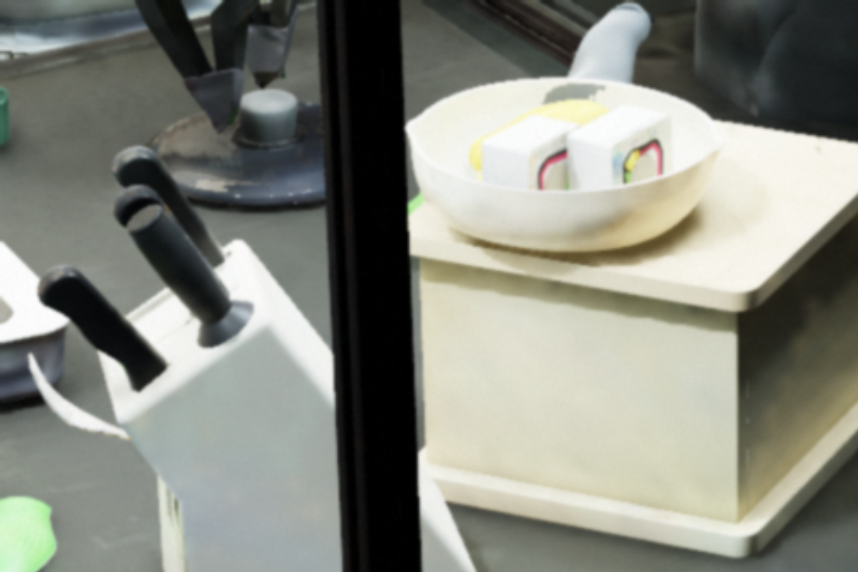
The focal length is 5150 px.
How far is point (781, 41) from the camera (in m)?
2.193
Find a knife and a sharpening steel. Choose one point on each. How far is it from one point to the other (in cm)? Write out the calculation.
Knife: pixel (86, 314), depth ≈ 179.7 cm
Sharpening steel: pixel (216, 324), depth ≈ 180.9 cm
Offset across the image ≈ 4.4 cm
Depth offset = 180.9 - 179.7 = 1.2 cm
Straight-line distance = sqrt(offset across the image^2 + depth offset^2) = sqrt(4.4^2 + 1.2^2) = 4.6 cm
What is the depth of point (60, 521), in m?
1.967
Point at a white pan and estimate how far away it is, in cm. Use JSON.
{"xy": [619, 38], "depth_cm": 202.1}
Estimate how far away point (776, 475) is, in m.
1.964
